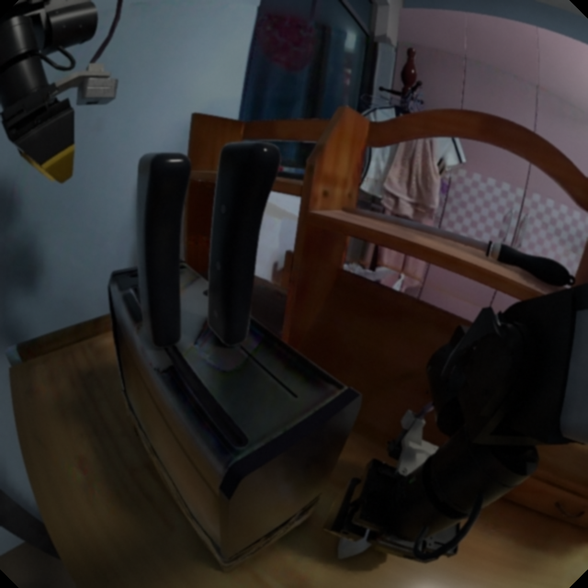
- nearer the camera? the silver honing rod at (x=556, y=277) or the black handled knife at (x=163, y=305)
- the black handled knife
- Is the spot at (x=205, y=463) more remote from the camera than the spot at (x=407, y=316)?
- no
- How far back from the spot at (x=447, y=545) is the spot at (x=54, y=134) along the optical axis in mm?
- 60 millimeters
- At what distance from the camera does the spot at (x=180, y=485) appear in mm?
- 158 millimeters
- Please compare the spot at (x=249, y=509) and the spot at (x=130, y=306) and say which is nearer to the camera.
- the spot at (x=249, y=509)
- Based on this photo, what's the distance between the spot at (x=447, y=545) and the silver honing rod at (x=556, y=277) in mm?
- 274 millimeters
